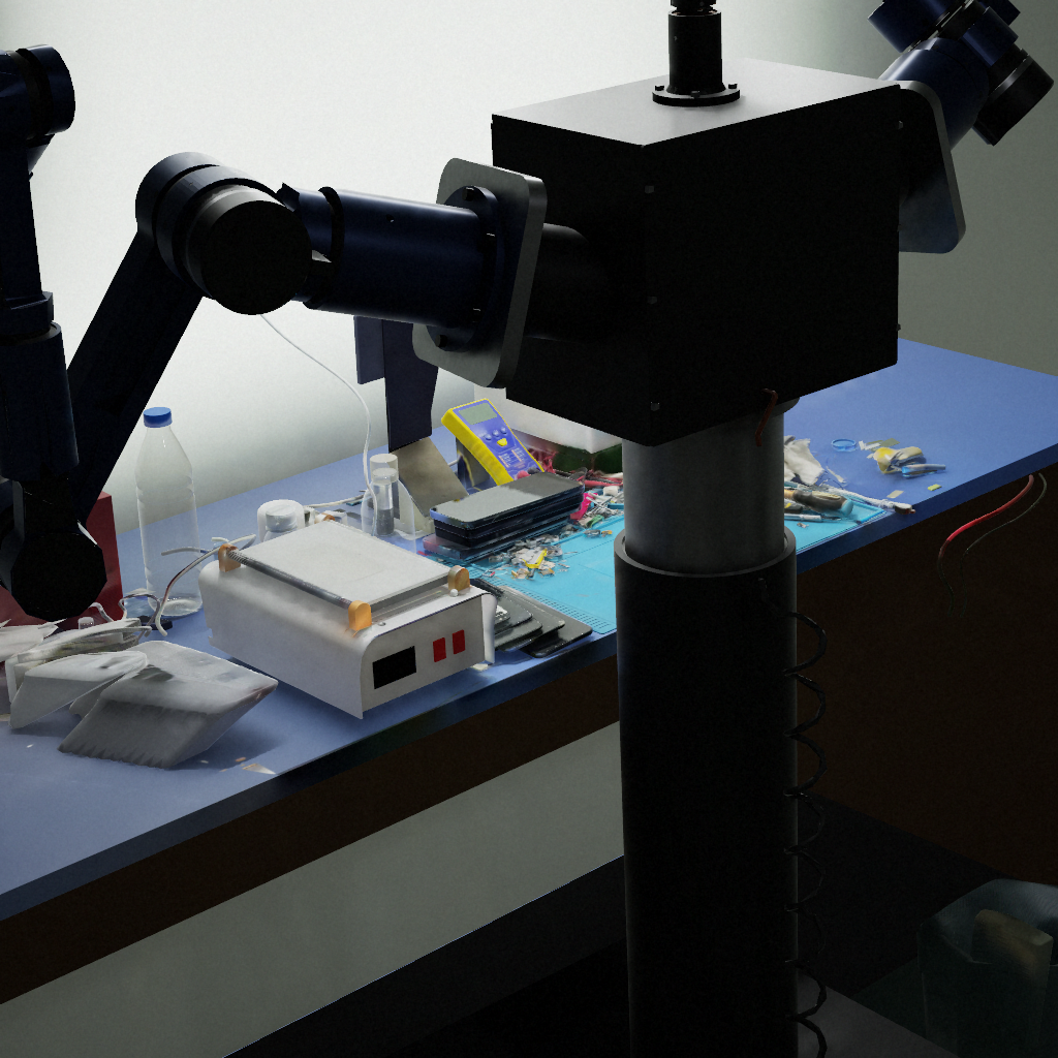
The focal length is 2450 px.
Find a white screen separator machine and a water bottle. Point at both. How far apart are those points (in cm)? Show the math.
White screen separator machine: at (262, 601), depth ≈ 240.0 cm
Water bottle: at (163, 519), depth ≈ 255.2 cm
Difference across the image ≈ 14.5 cm
Depth difference = 255.2 − 240.0 = 15.2 cm
Total distance = √(difference across the image² + depth difference²) = √(14.5² + 15.2²) = 21.0 cm
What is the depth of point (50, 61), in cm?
170.5
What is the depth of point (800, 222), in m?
1.975
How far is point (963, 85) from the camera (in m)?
2.210
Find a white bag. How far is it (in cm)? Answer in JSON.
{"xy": [78, 673], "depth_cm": 234.7}
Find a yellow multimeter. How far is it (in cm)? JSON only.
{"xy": [479, 441], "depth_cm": 286.7}
